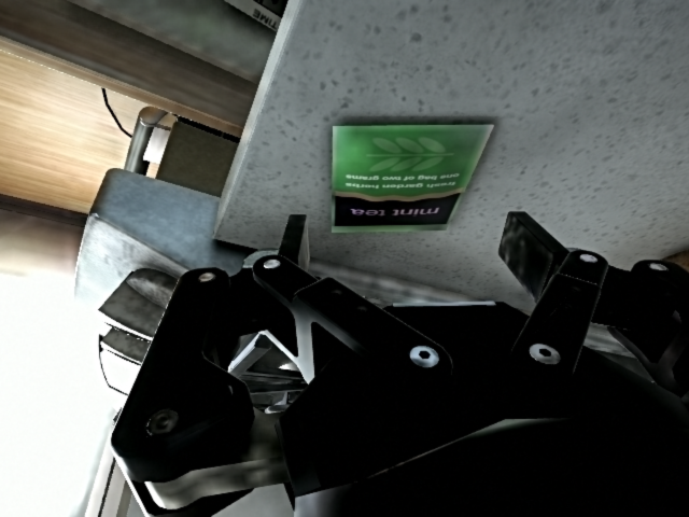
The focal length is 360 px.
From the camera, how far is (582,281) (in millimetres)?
95

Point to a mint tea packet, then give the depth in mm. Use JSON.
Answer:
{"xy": [436, 166], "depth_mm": 167}

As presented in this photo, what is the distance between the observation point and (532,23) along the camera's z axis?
0.118m

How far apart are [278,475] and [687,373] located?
4.34 inches

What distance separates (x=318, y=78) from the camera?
13.5 centimetres

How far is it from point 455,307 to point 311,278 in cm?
4.1

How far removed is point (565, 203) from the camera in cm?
19.8

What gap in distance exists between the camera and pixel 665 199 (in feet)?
0.643

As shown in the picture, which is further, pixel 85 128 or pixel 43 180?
pixel 43 180

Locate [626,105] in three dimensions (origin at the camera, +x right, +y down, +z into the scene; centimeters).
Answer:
(11.4, -6.2, 14.5)

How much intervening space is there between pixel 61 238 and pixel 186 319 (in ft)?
6.127

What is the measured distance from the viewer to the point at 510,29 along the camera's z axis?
0.120 metres

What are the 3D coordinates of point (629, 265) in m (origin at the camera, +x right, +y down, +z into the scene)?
(0.207, 0.005, 0.259)

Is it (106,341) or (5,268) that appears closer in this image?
(106,341)

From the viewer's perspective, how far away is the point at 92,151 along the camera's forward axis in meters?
1.333

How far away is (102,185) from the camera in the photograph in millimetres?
218

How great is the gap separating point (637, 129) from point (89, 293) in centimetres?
37.6

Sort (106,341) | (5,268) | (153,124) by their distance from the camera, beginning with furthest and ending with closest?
1. (5,268)
2. (153,124)
3. (106,341)
